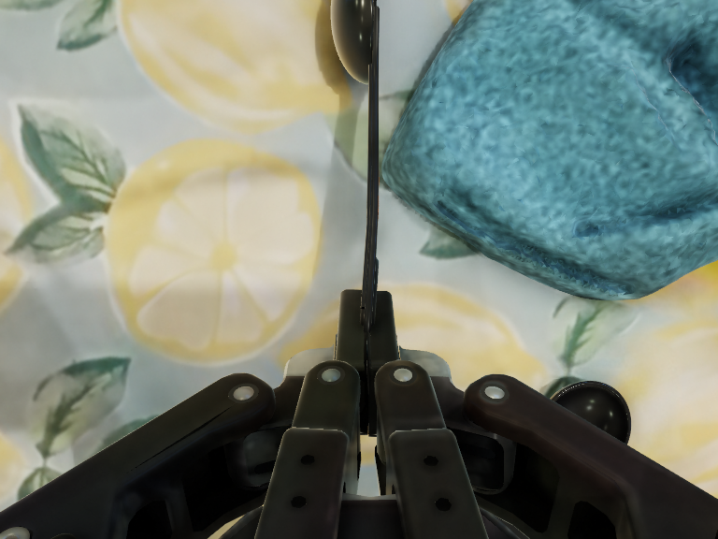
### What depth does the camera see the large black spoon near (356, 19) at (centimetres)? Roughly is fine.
19 cm

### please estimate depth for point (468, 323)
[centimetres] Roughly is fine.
23 cm

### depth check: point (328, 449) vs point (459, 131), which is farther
Point (459, 131)

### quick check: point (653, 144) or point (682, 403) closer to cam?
Point (653, 144)

